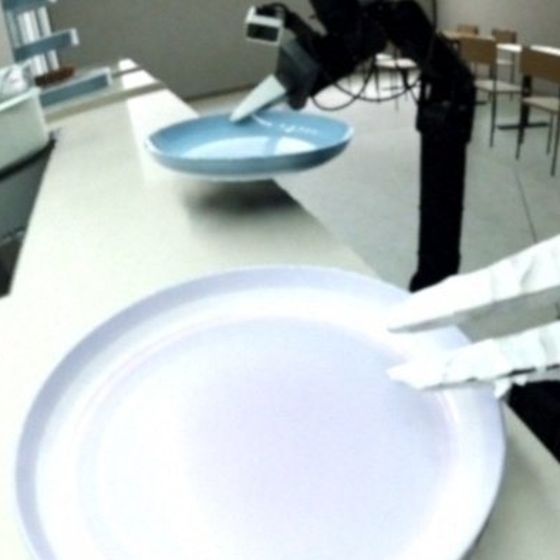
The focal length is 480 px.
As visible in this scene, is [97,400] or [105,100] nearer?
[97,400]

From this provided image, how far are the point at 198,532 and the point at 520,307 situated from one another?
13.8cm

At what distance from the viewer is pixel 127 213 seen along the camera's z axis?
1.540 ft

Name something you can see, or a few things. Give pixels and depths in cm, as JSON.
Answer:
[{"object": "purple dish", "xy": [226, 435], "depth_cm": 18.7}, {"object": "tiered rack", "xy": [61, 94], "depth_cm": 150.1}, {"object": "blue dish", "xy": [277, 135], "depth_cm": 50.2}]

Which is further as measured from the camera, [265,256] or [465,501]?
[265,256]

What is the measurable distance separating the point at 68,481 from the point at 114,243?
275 mm

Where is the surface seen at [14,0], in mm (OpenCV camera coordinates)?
(-894, -987, 1273)

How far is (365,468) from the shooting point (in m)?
0.168

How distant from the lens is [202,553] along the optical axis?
144mm

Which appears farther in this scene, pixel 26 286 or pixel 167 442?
pixel 26 286

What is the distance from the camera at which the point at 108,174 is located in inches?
23.75

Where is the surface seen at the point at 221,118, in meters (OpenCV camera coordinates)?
(-0.065, -0.181, 0.510)

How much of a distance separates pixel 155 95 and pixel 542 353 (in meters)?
1.201

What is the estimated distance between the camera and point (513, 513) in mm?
162

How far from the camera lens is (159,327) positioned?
0.247m

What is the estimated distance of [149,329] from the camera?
24.4cm

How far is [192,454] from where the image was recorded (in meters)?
0.181

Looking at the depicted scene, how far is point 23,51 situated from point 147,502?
67.50 inches
